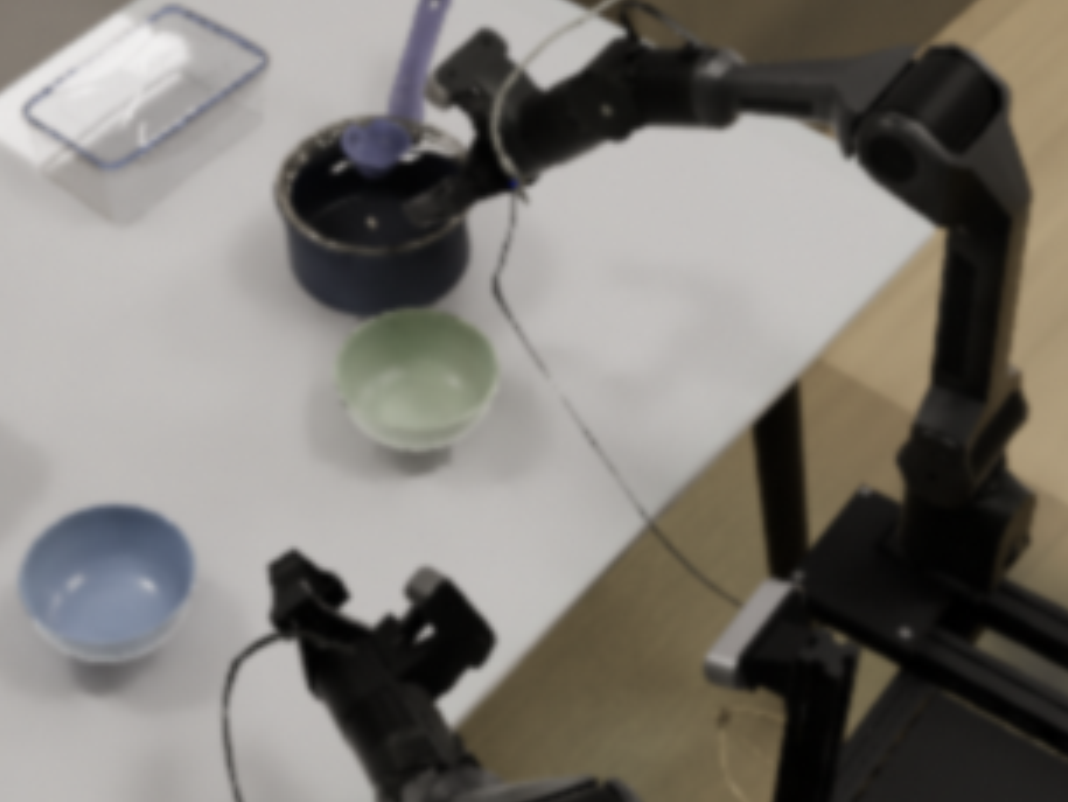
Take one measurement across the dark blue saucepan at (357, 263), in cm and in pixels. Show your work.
True size ≈ 15.0 cm
Edges: (287, 258), (465, 271)
Size in the image = sqrt((465 - 287)^2 + (271 - 258)^2) = 178 px
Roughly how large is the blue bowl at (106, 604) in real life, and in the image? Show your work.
True size ≈ 13.2 cm
Edges: (17, 583), (196, 583)
Size in the image = 196 - 17 = 179 px
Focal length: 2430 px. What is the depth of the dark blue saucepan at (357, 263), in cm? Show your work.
Distance from the camera = focal length * true size / size in the image = 2430 * 15.0 / 178 = 204.8 cm
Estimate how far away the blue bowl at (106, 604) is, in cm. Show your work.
Distance from the camera = focal length * true size / size in the image = 2430 * 13.2 / 179 = 179.2 cm
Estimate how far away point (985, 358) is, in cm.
169.3
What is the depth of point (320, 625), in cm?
155.5
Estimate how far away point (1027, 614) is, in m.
1.868
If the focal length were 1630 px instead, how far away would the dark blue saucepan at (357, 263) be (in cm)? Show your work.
Distance from the camera = focal length * true size / size in the image = 1630 * 15.0 / 178 = 137.4 cm
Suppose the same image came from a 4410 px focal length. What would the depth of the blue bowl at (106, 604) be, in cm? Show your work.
Distance from the camera = focal length * true size / size in the image = 4410 * 13.2 / 179 = 325.2 cm
